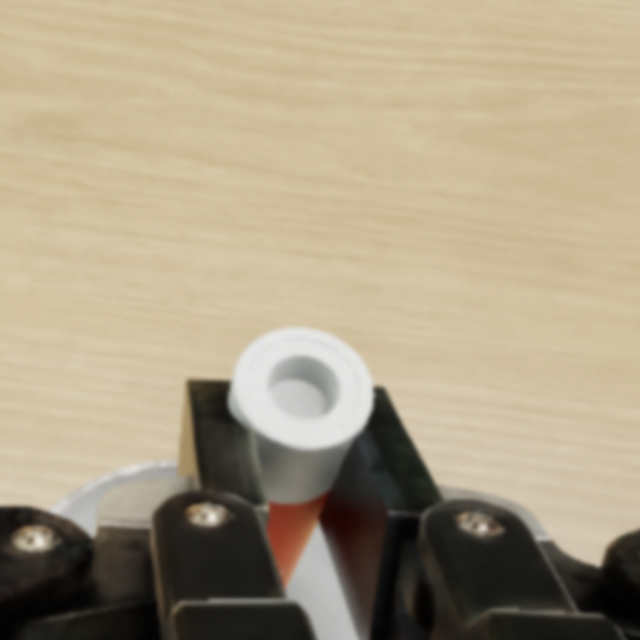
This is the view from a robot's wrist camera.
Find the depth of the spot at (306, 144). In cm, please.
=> approx. 46.6cm
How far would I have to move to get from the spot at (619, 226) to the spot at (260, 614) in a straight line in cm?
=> approx. 40.0cm
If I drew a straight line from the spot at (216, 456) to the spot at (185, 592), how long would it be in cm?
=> approx. 3.5cm
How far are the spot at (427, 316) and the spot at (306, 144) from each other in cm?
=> approx. 8.1cm
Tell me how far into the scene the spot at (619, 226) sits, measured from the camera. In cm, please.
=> approx. 48.0cm
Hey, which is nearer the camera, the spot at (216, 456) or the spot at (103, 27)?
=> the spot at (216, 456)
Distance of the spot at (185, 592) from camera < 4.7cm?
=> no
